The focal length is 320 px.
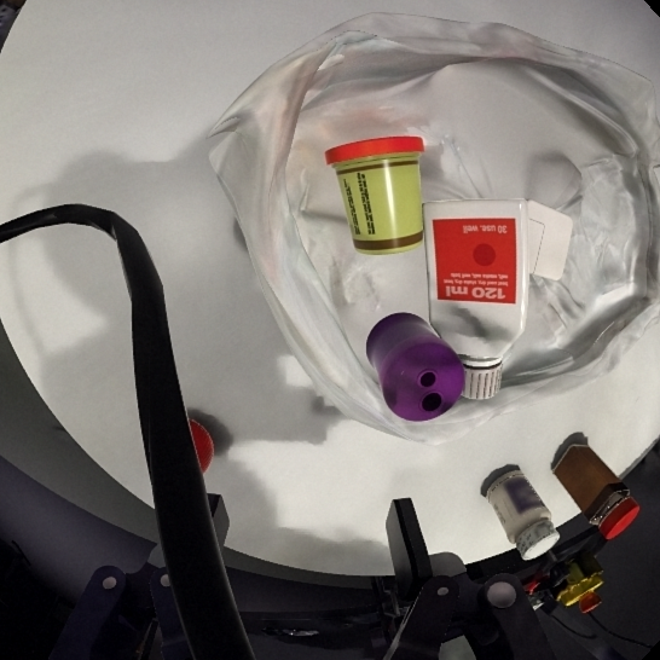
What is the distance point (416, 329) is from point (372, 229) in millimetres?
61

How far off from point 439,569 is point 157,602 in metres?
0.088

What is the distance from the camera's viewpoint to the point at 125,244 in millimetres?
49

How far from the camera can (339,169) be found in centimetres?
13.9

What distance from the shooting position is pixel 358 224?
148 millimetres

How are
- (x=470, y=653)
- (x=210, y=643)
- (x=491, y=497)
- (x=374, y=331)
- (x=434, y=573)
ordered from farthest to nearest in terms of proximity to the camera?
(x=470, y=653)
(x=491, y=497)
(x=374, y=331)
(x=434, y=573)
(x=210, y=643)

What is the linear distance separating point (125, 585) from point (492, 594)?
11.0 centimetres

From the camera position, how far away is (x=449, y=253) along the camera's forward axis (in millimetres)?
153

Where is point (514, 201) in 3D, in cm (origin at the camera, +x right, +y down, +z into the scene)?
(8.7, -6.0, 12.4)

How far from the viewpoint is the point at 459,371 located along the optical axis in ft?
0.486

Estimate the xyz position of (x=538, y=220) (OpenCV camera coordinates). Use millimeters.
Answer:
(123, -64, 152)

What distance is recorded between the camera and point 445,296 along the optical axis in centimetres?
16.3

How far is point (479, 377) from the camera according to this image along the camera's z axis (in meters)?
0.169

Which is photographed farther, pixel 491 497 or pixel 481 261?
pixel 491 497

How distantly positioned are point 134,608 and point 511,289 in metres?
0.203

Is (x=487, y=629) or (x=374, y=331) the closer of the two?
(x=487, y=629)

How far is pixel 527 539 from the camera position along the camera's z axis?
0.633 feet
